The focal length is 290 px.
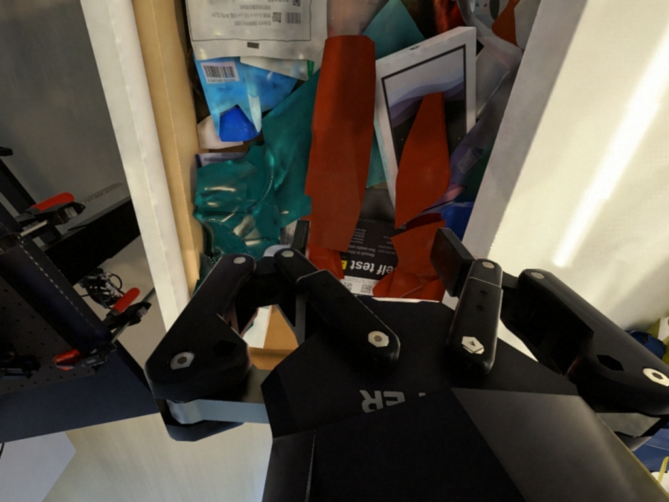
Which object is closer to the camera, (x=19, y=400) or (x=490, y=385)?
(x=490, y=385)

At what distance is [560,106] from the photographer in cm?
16.5

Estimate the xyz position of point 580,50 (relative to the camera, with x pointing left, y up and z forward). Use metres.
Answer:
(-0.131, 0.107, 0.153)

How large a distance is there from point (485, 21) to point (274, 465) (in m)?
0.359

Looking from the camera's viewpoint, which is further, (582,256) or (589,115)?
(582,256)

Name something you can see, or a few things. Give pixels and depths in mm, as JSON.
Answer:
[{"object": "blue packet", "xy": [264, 90], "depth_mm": 290}, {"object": "red sheet", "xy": [341, 65], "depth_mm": 236}]

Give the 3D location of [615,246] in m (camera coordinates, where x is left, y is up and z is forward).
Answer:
(-0.208, 0.004, 0.212)

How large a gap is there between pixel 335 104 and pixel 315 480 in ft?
0.866

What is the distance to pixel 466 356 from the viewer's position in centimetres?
7.4

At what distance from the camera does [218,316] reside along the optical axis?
3.33 inches

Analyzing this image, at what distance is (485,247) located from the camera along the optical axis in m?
0.214

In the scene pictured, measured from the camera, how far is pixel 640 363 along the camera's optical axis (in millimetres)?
81

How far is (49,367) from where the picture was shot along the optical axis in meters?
0.482

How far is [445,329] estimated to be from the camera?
91 mm

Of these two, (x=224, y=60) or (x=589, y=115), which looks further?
(x=224, y=60)

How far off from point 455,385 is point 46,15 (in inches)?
54.08

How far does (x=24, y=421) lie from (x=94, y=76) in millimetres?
974

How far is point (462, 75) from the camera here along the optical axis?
0.863ft
